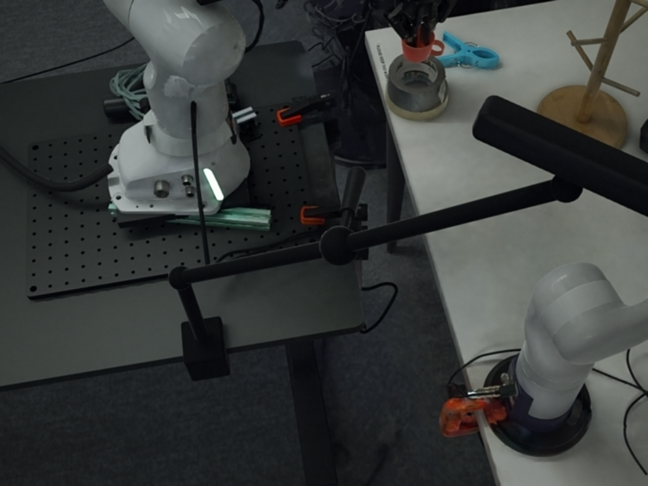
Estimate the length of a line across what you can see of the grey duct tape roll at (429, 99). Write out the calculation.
Actual size ≈ 10.2 cm
Edge pixels: (388, 82), (444, 82)
Apparent size = 444 - 388 = 56 px
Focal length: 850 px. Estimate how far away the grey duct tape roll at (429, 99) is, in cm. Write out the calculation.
Depth = focal length × actual size / apparent size = 850 × 10.2 / 56 = 154.8 cm
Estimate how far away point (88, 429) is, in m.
2.05
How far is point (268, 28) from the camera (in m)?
2.73
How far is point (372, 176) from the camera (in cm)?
241.2
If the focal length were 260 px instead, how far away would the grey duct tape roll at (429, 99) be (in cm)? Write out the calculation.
Depth = focal length × actual size / apparent size = 260 × 10.2 / 56 = 47.4 cm
